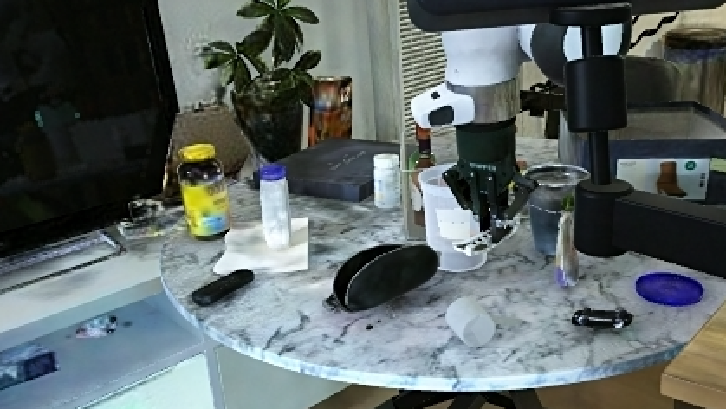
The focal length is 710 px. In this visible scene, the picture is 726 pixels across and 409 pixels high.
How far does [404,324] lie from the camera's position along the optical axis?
0.928 meters

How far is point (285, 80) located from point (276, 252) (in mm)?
719

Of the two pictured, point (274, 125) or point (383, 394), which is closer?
point (274, 125)

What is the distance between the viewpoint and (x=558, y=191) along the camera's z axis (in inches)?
40.76

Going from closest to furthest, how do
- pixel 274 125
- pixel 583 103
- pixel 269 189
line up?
pixel 583 103
pixel 269 189
pixel 274 125

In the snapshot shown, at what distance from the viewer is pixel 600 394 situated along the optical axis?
75.56 inches

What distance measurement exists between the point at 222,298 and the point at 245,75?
2.864ft

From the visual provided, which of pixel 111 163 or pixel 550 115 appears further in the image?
pixel 550 115

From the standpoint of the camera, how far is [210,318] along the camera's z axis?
983mm

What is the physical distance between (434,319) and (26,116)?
104.6 centimetres

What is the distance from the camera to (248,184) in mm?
1534

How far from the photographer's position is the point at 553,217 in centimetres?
105.7

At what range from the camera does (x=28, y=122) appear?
1511 millimetres

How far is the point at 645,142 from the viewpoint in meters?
1.215

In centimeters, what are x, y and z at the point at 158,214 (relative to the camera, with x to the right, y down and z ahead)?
(-47.9, 2.2, 165.9)

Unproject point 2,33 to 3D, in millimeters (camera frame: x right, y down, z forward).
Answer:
(-738, -349, 1459)

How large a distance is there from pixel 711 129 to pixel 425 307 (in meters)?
0.786
